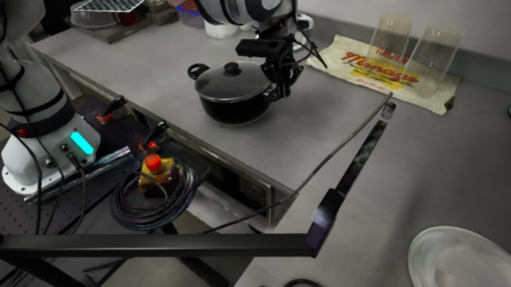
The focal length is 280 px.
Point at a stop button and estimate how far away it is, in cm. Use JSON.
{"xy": [164, 168], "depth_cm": 66.2}
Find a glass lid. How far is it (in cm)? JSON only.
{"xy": [211, 85], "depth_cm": 82.1}
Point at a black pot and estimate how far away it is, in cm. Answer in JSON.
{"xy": [233, 114], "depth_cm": 82.2}
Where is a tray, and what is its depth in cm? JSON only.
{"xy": [143, 22], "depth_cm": 139.4}
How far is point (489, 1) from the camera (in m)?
0.863
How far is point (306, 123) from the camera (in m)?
0.892
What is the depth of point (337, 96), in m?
0.984
